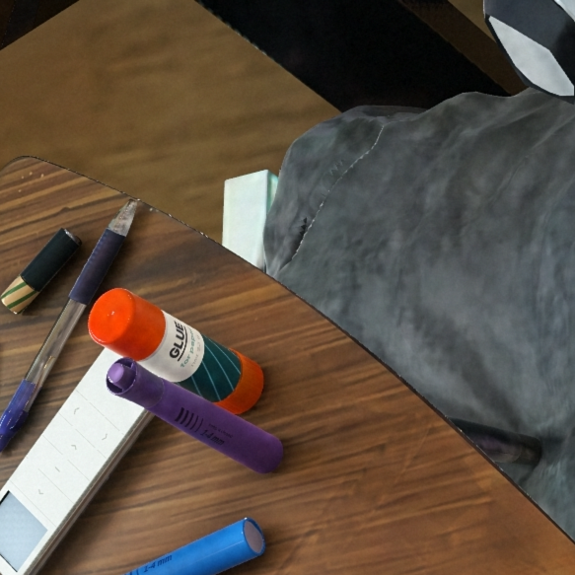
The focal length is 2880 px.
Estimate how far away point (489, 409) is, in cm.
188.9
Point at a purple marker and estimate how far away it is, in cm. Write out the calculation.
Location: (176, 400)
Edges: (206, 444), (225, 409)
Span in pixels = √((225 - 206)² + (444 - 409)²) = 40 px
True span ≈ 1.8 cm
Depth = focal length × true span / span in pixels = 2880 × 1.8 / 40 = 129.6 cm
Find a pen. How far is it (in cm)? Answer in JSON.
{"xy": [62, 329], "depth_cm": 142.8}
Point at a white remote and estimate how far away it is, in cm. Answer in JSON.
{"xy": [104, 427], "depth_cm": 138.3}
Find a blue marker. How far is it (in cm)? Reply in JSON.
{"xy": [187, 560], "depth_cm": 132.7}
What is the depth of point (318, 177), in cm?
204.5
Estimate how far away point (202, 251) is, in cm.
140.4
